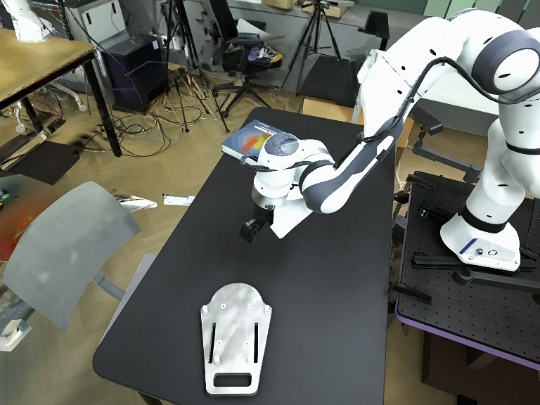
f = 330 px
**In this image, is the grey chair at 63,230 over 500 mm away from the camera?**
Yep.

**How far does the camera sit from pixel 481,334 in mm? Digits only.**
869

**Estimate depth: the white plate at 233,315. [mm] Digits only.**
876

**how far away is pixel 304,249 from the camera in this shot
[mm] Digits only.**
1064

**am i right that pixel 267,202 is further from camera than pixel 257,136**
Nope.

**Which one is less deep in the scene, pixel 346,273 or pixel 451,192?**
pixel 346,273

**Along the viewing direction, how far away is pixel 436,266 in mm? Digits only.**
1003

